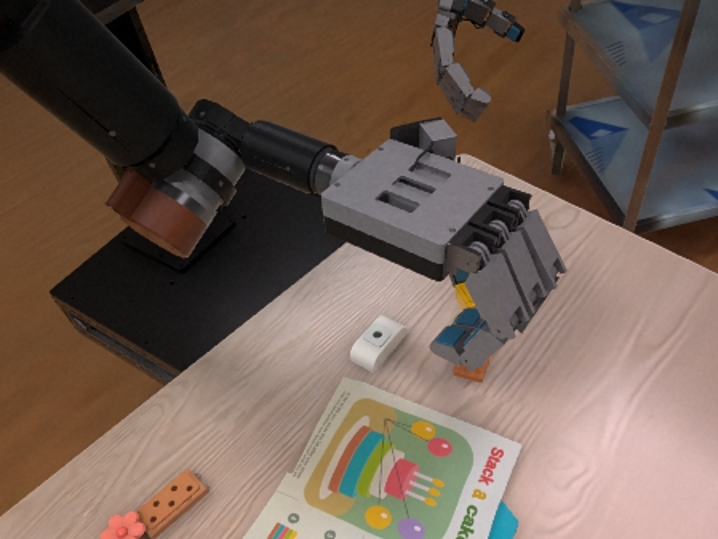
Prompt: Nearer to camera: the instruction booklet @ (373, 530), or the white curved brick @ (378, 346)?
Response: The instruction booklet

Prompt: Nearer to camera: the spot at (23, 482), or the flat rectangular block @ (184, 491)?
Response: The flat rectangular block @ (184, 491)

Prompt: Nearer to camera: the spot at (133, 279), or the spot at (507, 530)?
Response: The spot at (507, 530)

Prompt: Nearer to camera: the spot at (437, 171), or the spot at (547, 80)?
Response: The spot at (437, 171)

